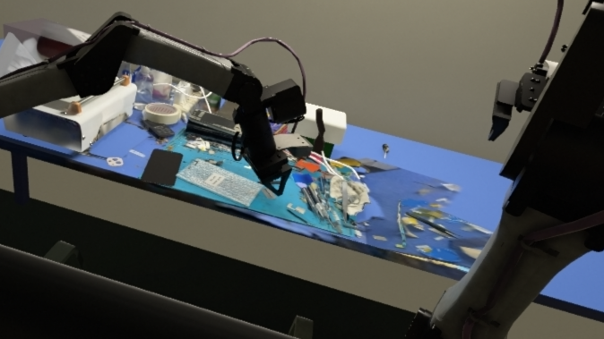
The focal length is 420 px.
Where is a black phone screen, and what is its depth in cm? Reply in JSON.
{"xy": [155, 172], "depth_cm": 90.4}
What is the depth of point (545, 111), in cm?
27.3
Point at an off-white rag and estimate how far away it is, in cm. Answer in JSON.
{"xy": [351, 207], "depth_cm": 89.7}
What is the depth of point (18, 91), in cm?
64.7
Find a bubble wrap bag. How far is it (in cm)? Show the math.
Location: (241, 188)
Opposite edges: (185, 167), (256, 196)
Apparent size = √((256 - 185)² + (196 - 167)²) = 77 px
True size ≈ 17.3 cm
Depth = focal length · true size / apparent size = 420 · 17.3 / 77 = 94.4 cm
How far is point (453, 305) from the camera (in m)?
0.403
